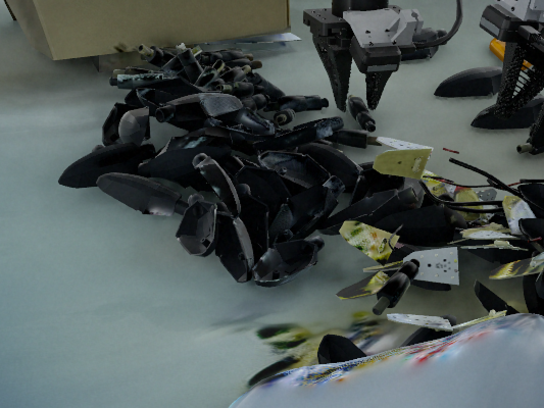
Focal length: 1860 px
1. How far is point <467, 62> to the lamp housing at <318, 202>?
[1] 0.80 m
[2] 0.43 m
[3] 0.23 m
[2]
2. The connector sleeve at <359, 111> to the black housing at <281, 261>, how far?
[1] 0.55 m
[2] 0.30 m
[2]
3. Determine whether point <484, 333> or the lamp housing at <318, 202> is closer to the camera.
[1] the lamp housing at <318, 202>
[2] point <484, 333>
[2]
